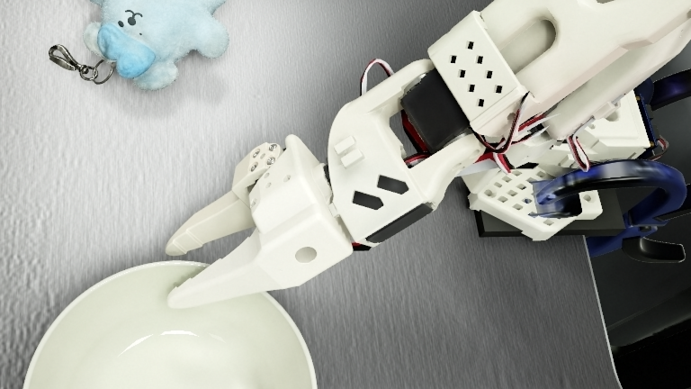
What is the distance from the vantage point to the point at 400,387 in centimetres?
44.5

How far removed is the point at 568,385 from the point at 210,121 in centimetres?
27.6

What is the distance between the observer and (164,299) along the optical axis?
0.407 metres

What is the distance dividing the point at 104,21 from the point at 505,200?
27.4 cm

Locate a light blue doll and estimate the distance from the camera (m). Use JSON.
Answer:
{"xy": [135, 25], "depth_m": 0.460}

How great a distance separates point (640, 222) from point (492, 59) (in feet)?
0.809

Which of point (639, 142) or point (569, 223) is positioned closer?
point (639, 142)

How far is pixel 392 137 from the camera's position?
36.6 centimetres

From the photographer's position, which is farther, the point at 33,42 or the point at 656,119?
the point at 656,119

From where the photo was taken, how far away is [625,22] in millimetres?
312

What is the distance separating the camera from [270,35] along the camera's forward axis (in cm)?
53.0

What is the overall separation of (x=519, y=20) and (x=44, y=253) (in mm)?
285

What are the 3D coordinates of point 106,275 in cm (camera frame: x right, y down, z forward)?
(-13.5, 4.6, 43.5)

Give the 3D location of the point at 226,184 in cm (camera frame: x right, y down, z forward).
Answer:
(-7.4, -0.6, 47.5)

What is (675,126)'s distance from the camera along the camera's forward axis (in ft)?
3.510

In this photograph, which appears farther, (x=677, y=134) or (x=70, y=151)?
(x=677, y=134)

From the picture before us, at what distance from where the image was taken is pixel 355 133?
0.363m

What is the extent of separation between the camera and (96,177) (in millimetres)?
458
